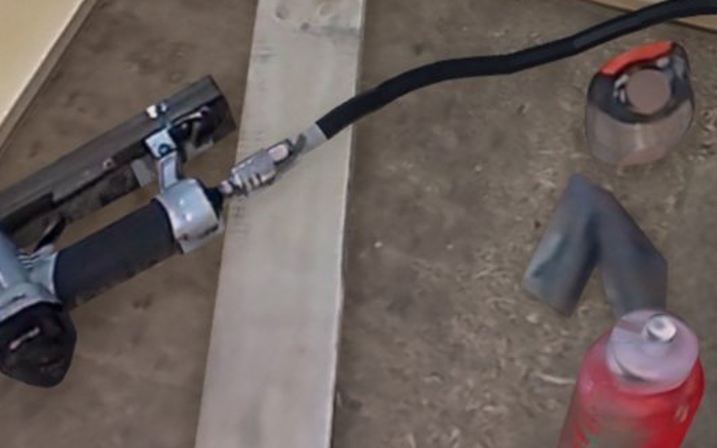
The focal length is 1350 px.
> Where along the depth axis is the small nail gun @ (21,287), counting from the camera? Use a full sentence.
The scene depth at the small nail gun @ (21,287) is 83.4cm.
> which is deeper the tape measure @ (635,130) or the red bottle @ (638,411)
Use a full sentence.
Out of the tape measure @ (635,130) and the red bottle @ (638,411), the one further from the camera is the tape measure.
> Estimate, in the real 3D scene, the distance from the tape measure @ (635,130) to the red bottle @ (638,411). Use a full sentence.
The distance from the tape measure @ (635,130) to the red bottle @ (638,411) is 28.7cm.
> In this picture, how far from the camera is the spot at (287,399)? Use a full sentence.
From the lens, the spot at (287,399) is about 81.5cm away.
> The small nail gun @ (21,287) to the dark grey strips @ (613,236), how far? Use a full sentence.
The small nail gun @ (21,287) and the dark grey strips @ (613,236) sit about 37.9cm from each other.
